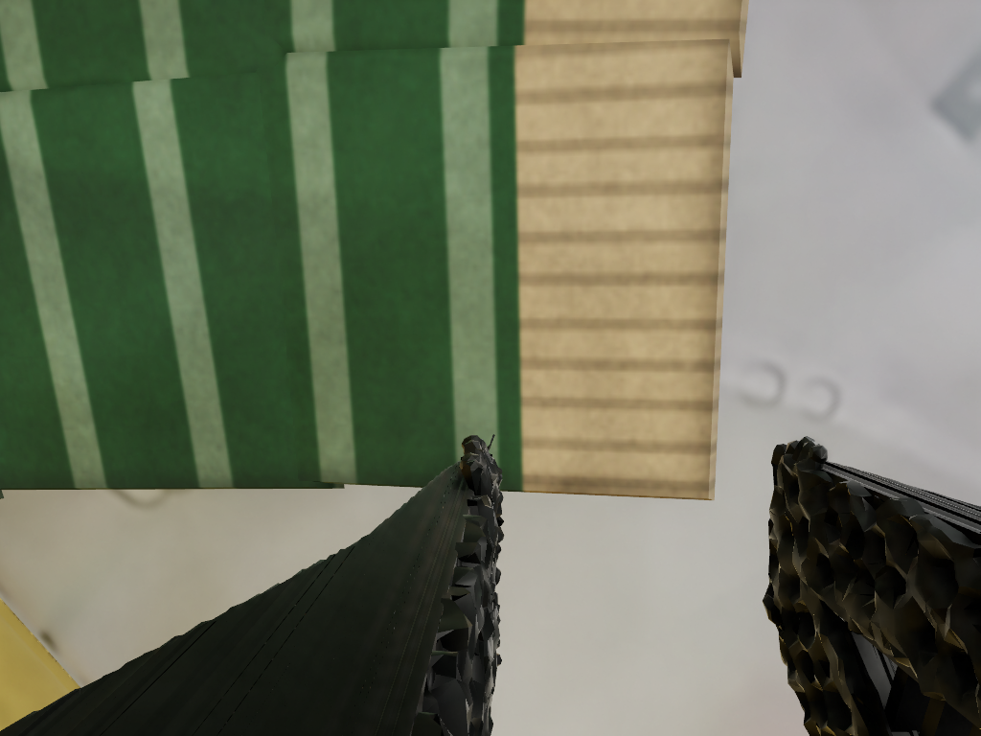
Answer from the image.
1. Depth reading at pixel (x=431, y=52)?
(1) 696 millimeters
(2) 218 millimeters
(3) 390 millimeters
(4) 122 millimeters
(4) 122 millimeters
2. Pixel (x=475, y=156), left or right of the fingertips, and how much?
18 millimeters to the left
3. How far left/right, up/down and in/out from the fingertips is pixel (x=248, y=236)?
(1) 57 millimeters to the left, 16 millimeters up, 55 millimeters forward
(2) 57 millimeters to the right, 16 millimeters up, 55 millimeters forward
(1) 57 millimeters to the left, 16 millimeters up, 55 millimeters forward
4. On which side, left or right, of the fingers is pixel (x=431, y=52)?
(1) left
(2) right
(1) left
